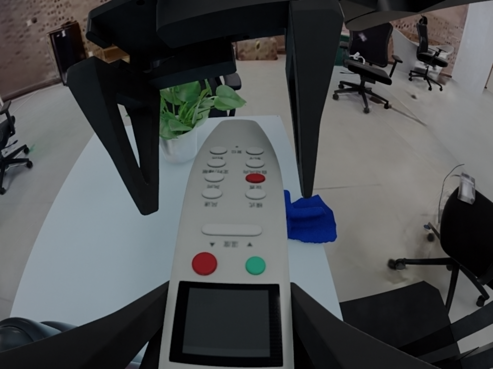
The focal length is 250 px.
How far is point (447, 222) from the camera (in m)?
0.812
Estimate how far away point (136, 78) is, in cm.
11.8
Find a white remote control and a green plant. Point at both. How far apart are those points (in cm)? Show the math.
White remote control: at (249, 307), depth ≈ 6.7 cm
Green plant: at (179, 133), depth ≈ 52.6 cm
Gap in the image plane ≈ 20.8 cm
Depth gap = 52.6 − 6.7 = 45.9 cm
Total distance = √(gap in the image plane² + depth gap²) = √(20.8² + 45.9²) = 50.4 cm
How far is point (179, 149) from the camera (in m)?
0.542
